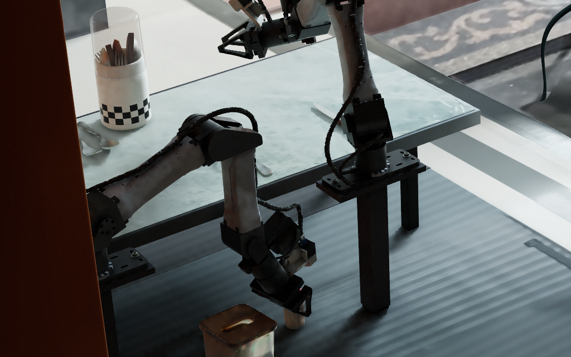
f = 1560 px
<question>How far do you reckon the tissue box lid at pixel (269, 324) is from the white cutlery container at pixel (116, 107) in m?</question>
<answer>0.60 m.</answer>
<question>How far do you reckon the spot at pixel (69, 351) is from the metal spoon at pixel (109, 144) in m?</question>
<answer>1.28 m.</answer>
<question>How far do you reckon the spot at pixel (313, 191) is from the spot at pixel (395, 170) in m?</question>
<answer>0.63 m.</answer>
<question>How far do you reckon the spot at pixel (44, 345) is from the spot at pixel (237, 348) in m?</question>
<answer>1.03 m.</answer>
